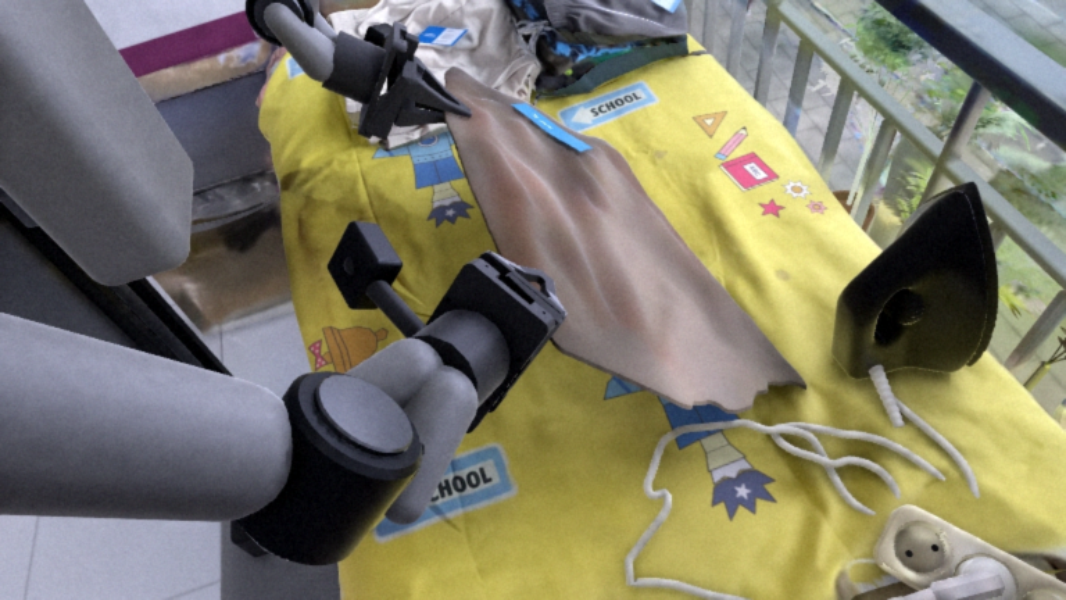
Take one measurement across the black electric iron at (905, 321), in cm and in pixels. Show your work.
True size ≈ 16.7 cm
Endpoints: (846, 374), (993, 243)
Size in pixels = √((993 − 846)² + (374 − 243)²) = 197 px
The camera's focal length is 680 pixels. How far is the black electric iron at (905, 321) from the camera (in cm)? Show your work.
Depth = focal length × true size / size in pixels = 680 × 16.7 / 197 = 57.6 cm
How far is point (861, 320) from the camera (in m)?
0.56
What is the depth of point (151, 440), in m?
0.22
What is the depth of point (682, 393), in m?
0.53
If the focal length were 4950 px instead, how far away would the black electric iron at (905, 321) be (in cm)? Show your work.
Depth = focal length × true size / size in pixels = 4950 × 16.7 / 197 = 419.6 cm
